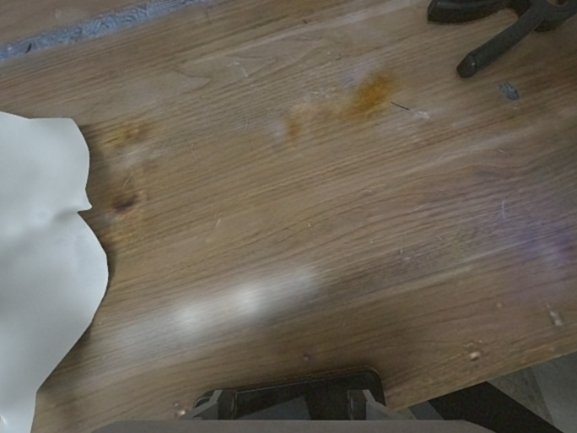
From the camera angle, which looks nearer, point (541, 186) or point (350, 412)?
point (350, 412)

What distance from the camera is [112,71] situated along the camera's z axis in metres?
0.284

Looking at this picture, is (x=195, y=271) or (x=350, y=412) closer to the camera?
(x=350, y=412)

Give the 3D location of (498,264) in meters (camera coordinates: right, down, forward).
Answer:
(0.203, 0.047, 0.242)

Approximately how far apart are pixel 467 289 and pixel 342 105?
219mm

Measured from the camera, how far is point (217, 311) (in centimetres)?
24.4

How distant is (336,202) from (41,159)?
27.9cm

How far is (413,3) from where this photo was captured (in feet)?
0.934

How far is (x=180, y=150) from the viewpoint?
0.882ft

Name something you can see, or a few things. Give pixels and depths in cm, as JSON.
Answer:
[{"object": "black hand grip exerciser", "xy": [474, 5], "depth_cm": 25.8}]

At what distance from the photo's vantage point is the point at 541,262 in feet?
0.791

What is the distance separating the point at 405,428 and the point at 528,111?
0.317 metres

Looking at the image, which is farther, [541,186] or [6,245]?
[541,186]

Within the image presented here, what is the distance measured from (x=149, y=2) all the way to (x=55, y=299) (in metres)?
0.318

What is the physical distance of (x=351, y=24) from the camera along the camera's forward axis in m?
0.283

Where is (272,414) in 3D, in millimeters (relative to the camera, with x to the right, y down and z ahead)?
(-13, 173, 219)

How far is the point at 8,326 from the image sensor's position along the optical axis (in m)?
0.202

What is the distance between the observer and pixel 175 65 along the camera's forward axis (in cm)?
28.3
